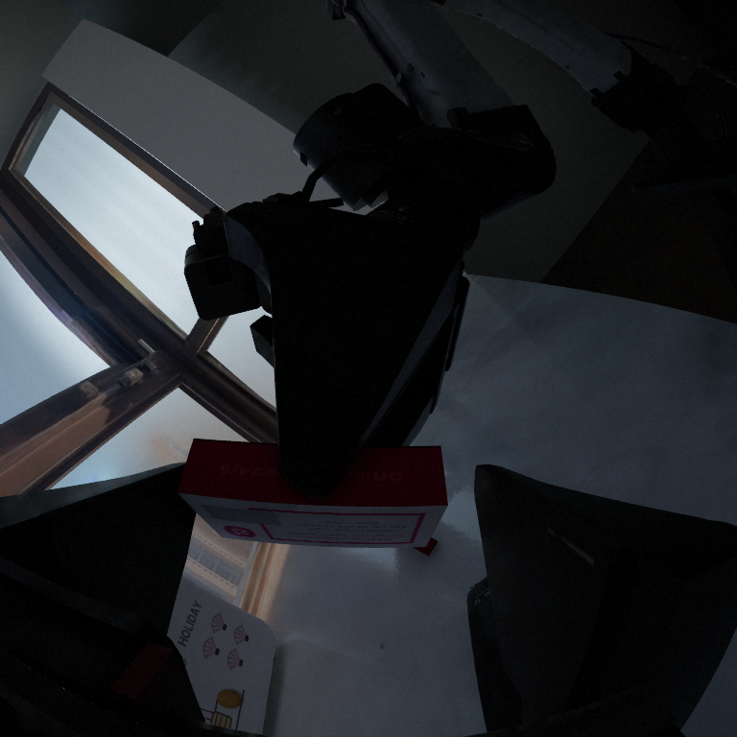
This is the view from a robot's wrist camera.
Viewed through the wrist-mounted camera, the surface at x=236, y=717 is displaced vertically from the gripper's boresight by 312 mm down.
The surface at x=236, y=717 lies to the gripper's left.
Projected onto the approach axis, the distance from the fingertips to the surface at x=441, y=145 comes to 79 mm.
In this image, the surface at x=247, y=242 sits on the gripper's left.
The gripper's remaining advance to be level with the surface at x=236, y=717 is 142 mm.
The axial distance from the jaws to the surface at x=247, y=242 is 25 mm.
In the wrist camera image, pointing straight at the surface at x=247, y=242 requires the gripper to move up.
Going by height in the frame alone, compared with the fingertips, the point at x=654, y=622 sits lower.
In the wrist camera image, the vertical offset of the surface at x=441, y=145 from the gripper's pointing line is 182 mm up.
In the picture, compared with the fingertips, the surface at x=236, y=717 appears lower.
